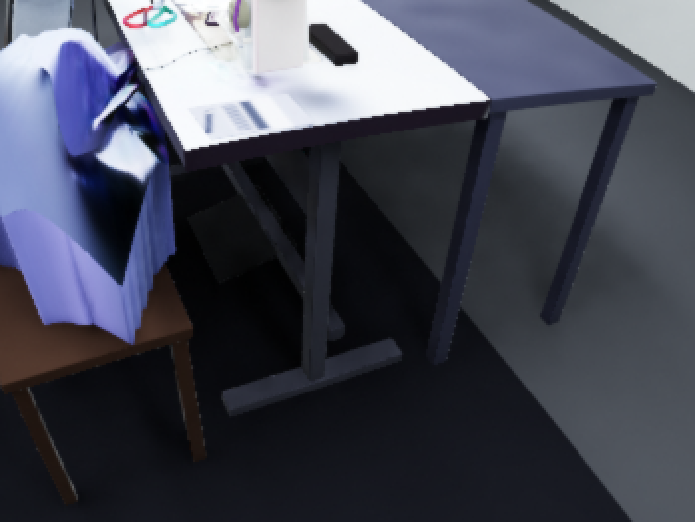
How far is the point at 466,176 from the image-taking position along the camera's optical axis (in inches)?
54.07

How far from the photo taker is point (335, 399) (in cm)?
160.0

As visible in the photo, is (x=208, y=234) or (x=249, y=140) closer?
(x=249, y=140)

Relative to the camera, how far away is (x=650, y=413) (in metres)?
1.62

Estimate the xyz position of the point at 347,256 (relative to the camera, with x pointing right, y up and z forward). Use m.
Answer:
(0.000, 0.014, 2.000)

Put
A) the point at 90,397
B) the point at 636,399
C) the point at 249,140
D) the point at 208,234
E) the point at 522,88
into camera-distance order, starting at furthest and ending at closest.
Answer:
the point at 208,234 → the point at 636,399 → the point at 90,397 → the point at 522,88 → the point at 249,140

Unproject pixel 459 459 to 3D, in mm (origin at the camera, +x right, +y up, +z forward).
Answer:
(246, -439, 1490)

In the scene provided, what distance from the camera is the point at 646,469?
1490 mm

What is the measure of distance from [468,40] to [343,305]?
0.77 m

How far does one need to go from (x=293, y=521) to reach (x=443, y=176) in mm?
1379

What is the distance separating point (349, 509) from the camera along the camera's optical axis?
1.38 metres

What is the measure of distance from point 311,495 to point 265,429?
198 mm

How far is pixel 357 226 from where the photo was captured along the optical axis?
6.926 feet

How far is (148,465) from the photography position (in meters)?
1.42

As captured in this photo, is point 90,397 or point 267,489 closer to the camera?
point 267,489

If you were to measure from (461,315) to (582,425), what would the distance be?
445 millimetres

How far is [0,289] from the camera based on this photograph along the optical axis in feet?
4.01
